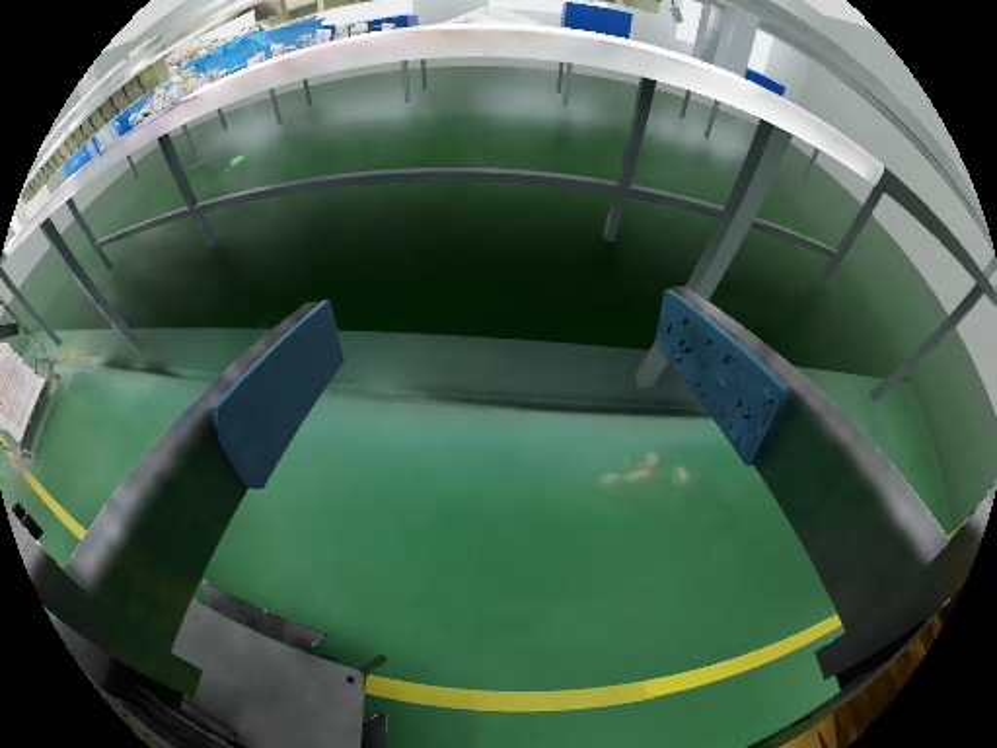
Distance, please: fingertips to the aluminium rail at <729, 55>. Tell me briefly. Estimated at 45cm.
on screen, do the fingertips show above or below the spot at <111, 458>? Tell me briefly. In the picture, the fingertips are above the spot at <111, 458>.
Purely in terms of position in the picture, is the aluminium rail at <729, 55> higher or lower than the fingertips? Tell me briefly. The aluminium rail at <729, 55> is higher in the picture.
